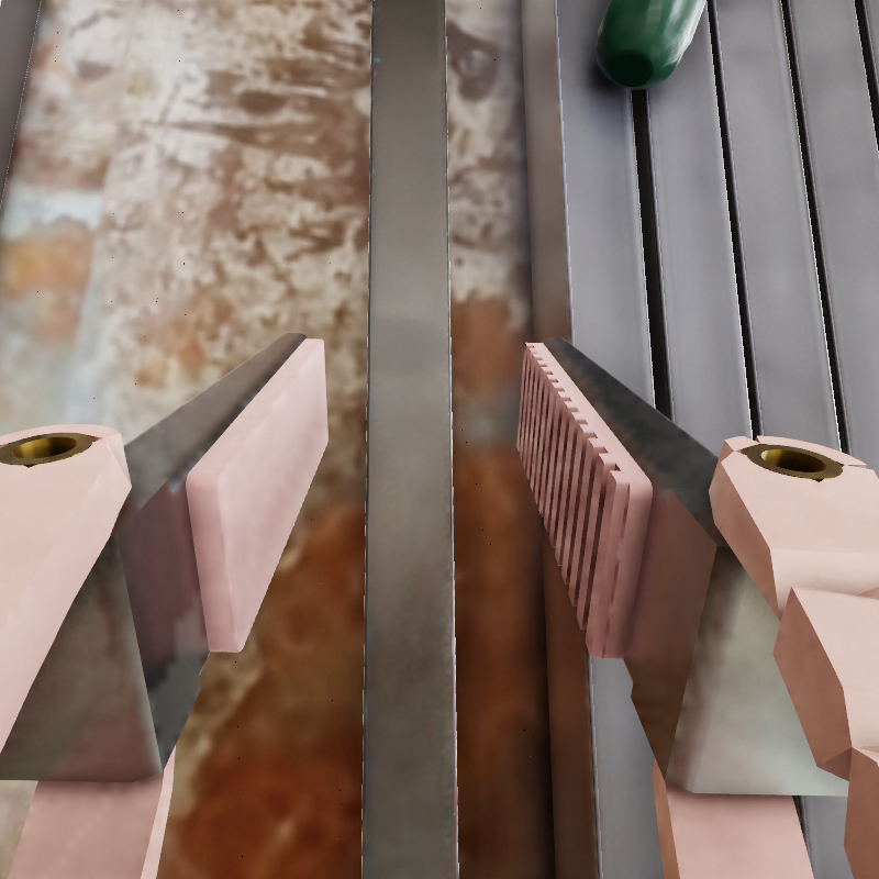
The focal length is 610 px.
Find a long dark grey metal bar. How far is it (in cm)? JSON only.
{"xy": [404, 422], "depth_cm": 13.1}
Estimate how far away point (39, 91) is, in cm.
18.7
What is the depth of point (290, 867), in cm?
15.1
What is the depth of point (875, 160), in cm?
15.1
